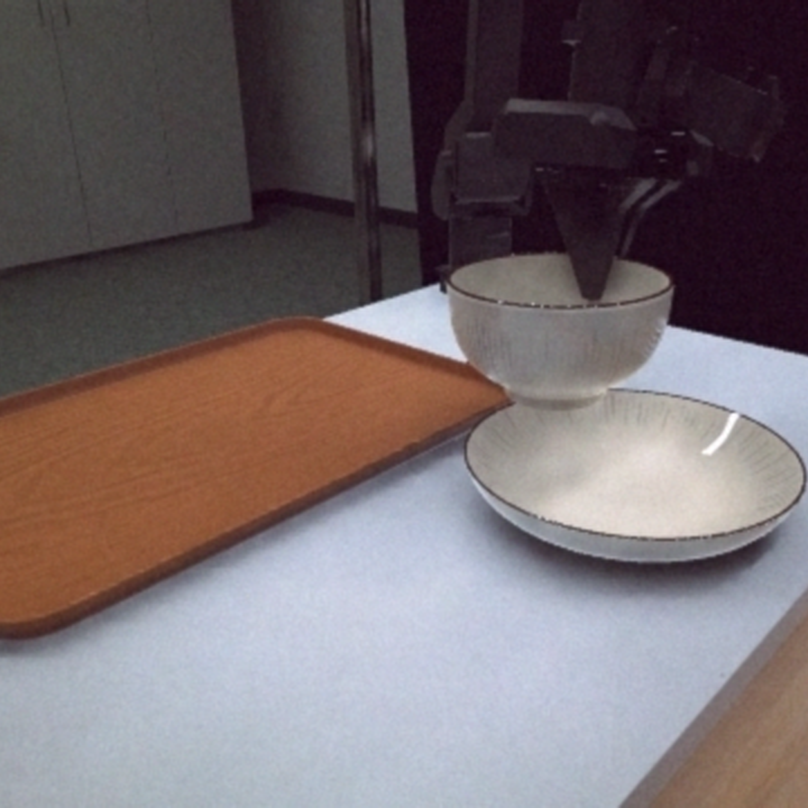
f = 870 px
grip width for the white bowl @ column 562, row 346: 10.4 centimetres
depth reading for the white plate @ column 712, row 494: 47.5 centimetres
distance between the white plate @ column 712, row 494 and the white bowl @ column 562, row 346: 13.6 centimetres
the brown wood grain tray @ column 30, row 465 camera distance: 52.5 centimetres
